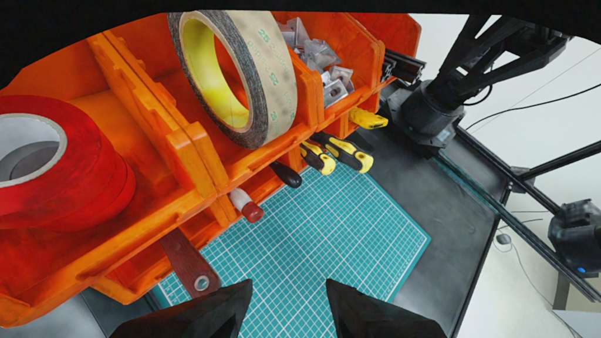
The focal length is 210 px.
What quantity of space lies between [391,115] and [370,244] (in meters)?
0.345

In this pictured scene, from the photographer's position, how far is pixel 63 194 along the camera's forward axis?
9.0 cm

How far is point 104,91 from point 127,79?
3.77 inches

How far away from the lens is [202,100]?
0.653 feet

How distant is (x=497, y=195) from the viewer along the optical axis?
23.67 inches

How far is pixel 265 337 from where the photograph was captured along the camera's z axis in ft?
1.047

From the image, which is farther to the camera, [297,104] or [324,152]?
[324,152]

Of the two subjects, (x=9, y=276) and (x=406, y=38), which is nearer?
(x=9, y=276)

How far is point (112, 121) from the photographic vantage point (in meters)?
0.183

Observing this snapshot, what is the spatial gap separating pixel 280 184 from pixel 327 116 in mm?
110

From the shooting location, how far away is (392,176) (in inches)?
21.02

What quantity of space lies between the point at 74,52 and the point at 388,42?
1.125 ft

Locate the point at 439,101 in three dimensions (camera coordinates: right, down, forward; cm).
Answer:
(34.6, -16.8, 53.3)

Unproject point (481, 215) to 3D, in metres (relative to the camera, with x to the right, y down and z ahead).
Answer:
(0.460, 0.117, 0.545)

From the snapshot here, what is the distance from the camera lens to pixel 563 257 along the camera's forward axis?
51.0cm

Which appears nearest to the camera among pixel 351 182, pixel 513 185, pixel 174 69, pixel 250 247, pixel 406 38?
pixel 174 69

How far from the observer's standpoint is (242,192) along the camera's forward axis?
235mm
